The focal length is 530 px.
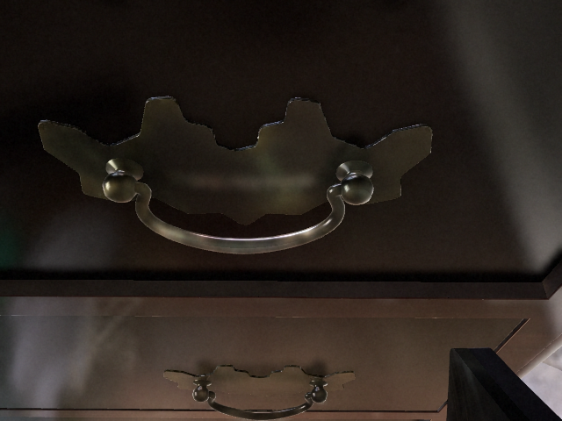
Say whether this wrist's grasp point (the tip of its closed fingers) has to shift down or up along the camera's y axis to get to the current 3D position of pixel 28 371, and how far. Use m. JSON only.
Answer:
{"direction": "down", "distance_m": 0.050}

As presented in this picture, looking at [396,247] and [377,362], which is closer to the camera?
[396,247]

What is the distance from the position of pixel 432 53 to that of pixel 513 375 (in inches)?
2.59

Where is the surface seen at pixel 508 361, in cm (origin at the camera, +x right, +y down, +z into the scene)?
(10.9, 7.2, 25.3)

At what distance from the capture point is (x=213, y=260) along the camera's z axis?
18.6 centimetres

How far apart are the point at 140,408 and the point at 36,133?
0.246 metres

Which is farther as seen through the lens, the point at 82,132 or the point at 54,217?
the point at 54,217

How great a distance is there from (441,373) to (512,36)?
204mm

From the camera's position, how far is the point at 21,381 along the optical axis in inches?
11.31

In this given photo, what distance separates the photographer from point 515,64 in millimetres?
114

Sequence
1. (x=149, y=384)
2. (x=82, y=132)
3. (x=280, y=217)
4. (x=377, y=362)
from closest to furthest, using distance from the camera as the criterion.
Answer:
1. (x=82, y=132)
2. (x=280, y=217)
3. (x=377, y=362)
4. (x=149, y=384)

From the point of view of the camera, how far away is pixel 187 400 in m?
0.316

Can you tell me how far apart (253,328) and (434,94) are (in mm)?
136

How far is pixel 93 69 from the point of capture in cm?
11.6

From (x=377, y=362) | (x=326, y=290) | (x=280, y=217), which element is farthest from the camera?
(x=377, y=362)

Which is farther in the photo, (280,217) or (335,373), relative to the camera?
(335,373)

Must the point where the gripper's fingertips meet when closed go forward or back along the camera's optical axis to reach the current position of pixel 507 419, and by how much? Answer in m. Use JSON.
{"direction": "back", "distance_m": 0.041}

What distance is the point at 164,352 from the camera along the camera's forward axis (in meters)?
0.247

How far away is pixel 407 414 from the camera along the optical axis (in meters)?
0.336

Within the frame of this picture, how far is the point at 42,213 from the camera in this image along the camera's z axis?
0.163m

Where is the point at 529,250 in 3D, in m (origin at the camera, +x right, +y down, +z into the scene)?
(0.084, 0.014, 0.179)

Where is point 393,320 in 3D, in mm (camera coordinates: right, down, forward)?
(46, 45, 215)

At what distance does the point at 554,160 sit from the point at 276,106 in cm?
7.6

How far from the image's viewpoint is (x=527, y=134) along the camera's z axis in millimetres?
132

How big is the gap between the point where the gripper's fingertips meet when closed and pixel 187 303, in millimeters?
91

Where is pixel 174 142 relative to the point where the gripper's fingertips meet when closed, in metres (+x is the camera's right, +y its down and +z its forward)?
(-0.016, -0.051, 0.021)

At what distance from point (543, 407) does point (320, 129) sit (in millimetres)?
78
